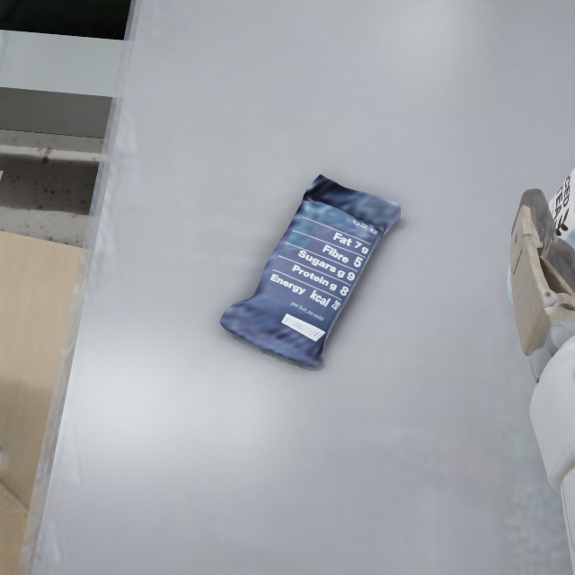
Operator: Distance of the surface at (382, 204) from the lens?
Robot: around 0.568 m
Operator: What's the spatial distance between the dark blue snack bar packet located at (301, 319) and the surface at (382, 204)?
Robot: around 0.097 m
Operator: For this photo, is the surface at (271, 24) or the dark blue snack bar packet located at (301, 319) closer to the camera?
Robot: the dark blue snack bar packet located at (301, 319)
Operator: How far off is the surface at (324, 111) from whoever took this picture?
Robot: around 0.612 m
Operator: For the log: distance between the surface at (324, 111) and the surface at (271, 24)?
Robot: around 0.085 m
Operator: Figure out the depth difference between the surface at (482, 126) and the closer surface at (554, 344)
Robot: around 0.202 m
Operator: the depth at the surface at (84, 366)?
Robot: around 0.549 m
